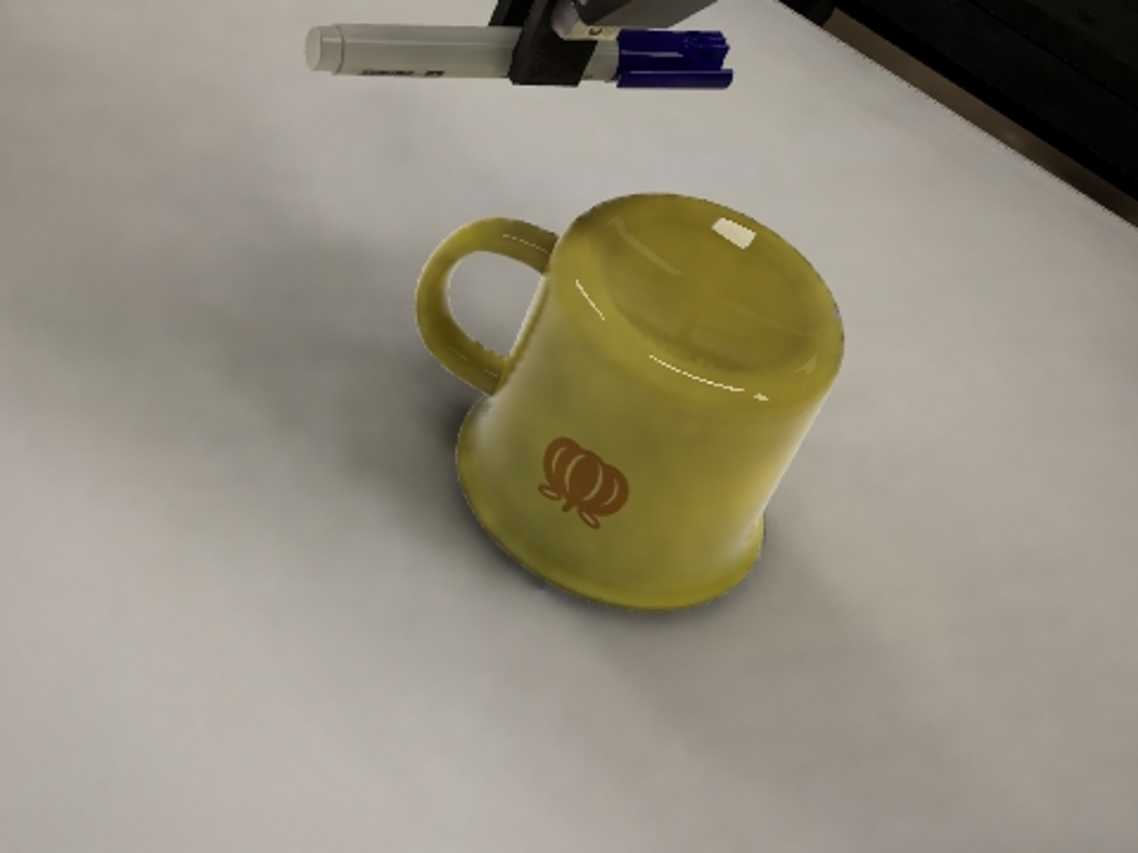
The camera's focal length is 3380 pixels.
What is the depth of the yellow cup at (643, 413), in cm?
98.9
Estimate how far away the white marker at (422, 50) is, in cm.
97.5
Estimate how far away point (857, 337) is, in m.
1.108
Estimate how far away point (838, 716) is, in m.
0.983
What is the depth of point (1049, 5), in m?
1.218
